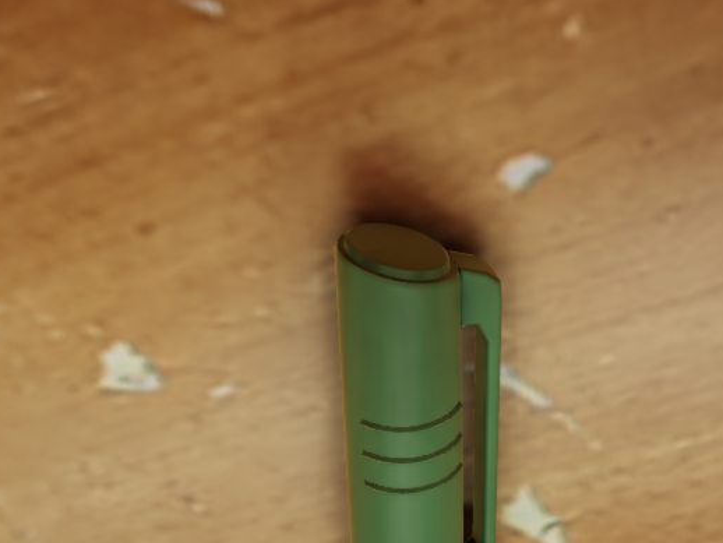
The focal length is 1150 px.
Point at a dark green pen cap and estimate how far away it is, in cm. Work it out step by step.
Location: (387, 479)
Endpoints: (341, 388), (499, 388)
Apparent size = 499 - 341 = 158 px
Actual size ≈ 1.7 cm
Distance = focal length * actual size / apparent size = 1150 * 1.7 / 158 = 12.4 cm
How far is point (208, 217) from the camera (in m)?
0.12
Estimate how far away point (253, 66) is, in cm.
11.5
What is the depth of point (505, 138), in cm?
11.8
